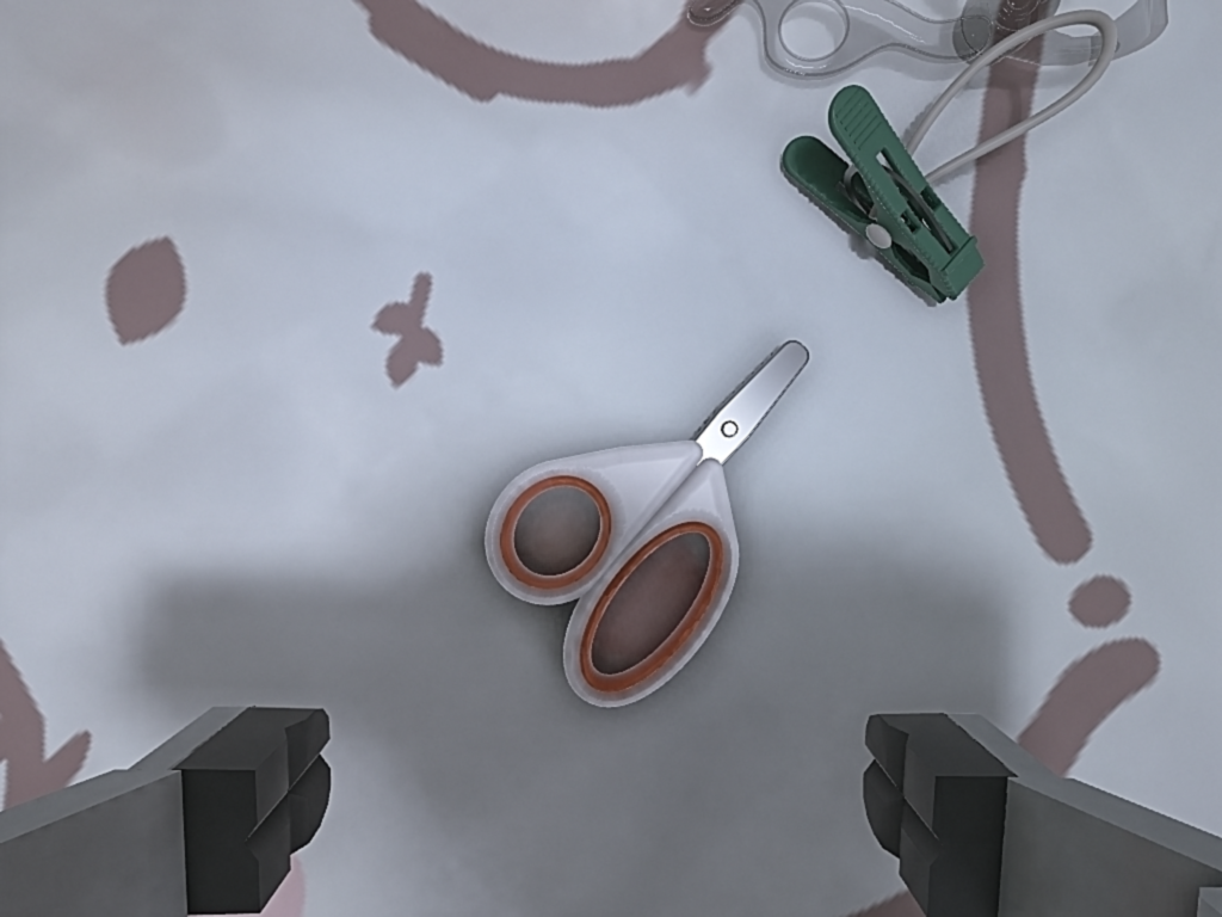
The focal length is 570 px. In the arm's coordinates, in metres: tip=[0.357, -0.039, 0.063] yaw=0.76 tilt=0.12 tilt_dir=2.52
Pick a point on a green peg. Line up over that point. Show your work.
Green peg: pixel (940, 246)
Going straight down, the gripper lands at: (606, 646)
Error right in the picture ≈ 0.073 m
Error up in the picture ≈ 0.094 m
Picture right, in the arm's axes = (cos(yaw), sin(yaw)) = (cos(0.76), sin(0.76)) = (0.725, 0.689)
Picture up, in the arm's axes = (-sin(yaw), cos(yaw)) = (-0.689, 0.725)
Move = error right · picture right + error up · picture up = 0.073 · (0.725, 0.689) + 0.094 · (-0.689, 0.725) = (-0.012, 0.118) m
Goal = tip + move = (0.357, -0.039) + (-0.012, 0.118) = (0.345, 0.079) m
Distance to move = √((-0.012)² + 0.118²) = 0.119 m
Lined up already (within 0.02 m)? 0.119 ≥ 0.02, so no
